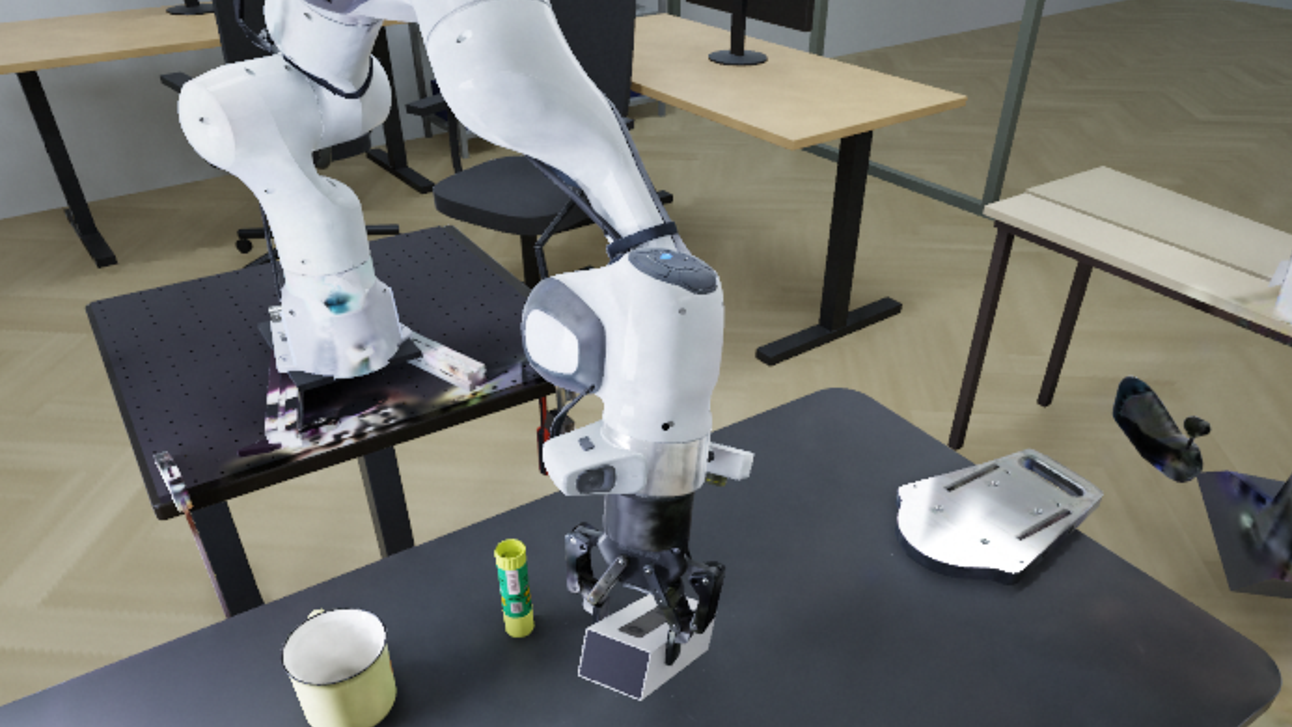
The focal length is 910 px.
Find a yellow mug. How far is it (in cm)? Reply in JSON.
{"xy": [349, 683], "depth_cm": 82.4}
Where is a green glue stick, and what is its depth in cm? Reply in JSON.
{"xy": [511, 567], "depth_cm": 91.3}
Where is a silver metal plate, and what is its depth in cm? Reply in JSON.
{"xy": [1031, 517], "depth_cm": 111.3}
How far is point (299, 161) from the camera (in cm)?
105.1
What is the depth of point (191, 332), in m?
1.374
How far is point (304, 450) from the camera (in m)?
1.138
